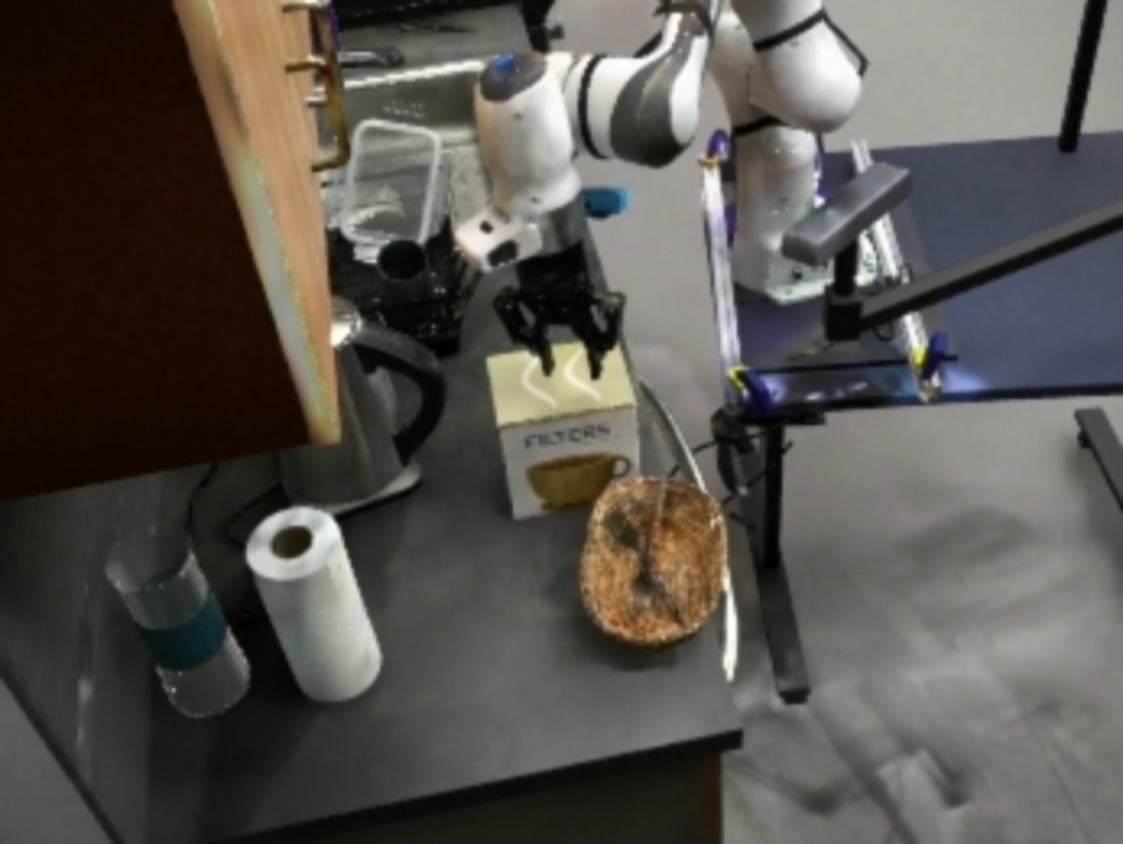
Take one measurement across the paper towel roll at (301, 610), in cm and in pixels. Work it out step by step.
Physical span: about 8.7 cm
Edge pixels: (272, 622), (356, 588)
Span in the image = sqrt((356 - 272)^2 + (622 - 588)^2) = 91 px
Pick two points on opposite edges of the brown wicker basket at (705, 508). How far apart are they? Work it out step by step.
Physical span: about 16.1 cm
Edge pixels: (584, 545), (723, 579)
Span in the image = sqrt((723 - 584)^2 + (579 - 545)^2) = 143 px
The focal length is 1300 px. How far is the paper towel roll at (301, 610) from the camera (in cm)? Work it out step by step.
Depth = focal length * physical span / span in the image = 1300 * 8.7 / 91 = 124.3 cm
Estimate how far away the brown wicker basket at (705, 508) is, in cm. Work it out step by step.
Depth = focal length * physical span / span in the image = 1300 * 16.1 / 143 = 146.4 cm
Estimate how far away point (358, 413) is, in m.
1.49
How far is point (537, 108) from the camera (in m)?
1.18
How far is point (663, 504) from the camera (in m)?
1.51
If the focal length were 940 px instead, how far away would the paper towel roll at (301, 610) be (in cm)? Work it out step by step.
Depth = focal length * physical span / span in the image = 940 * 8.7 / 91 = 89.9 cm
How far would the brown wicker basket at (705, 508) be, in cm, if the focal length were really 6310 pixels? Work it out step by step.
Depth = focal length * physical span / span in the image = 6310 * 16.1 / 143 = 710.4 cm
